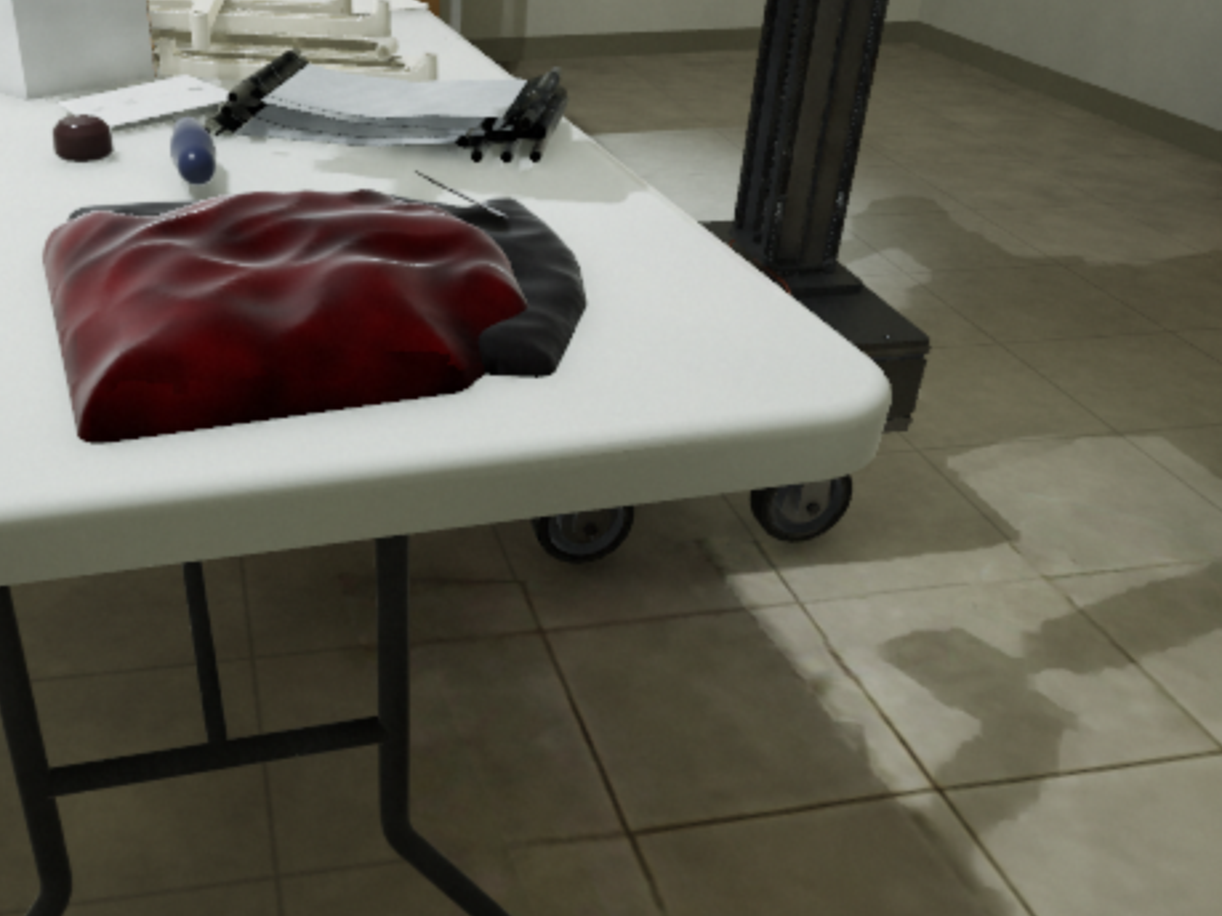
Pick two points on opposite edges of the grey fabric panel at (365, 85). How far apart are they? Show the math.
Actual span ≈ 25.1 cm
Opposite edges: (245, 77), (548, 98)
Apparent span = √((548 - 245)² + (98 - 77)²) = 304 px
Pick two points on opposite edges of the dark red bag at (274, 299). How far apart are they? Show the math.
Actual span ≈ 31.7 cm
Opposite edges: (56, 330), (574, 257)
Apparent span = √((574 - 56)² + (330 - 257)²) = 523 px
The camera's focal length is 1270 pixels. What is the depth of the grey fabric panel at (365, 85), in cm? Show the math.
Distance = focal length × actual span / apparent span = 1270 × 25.1 / 304 = 104.9 cm
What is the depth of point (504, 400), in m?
0.655
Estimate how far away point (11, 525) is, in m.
0.565
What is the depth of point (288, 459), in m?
0.601
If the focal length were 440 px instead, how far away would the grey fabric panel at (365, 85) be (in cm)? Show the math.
Distance = focal length × actual span / apparent span = 440 × 25.1 / 304 = 36.3 cm
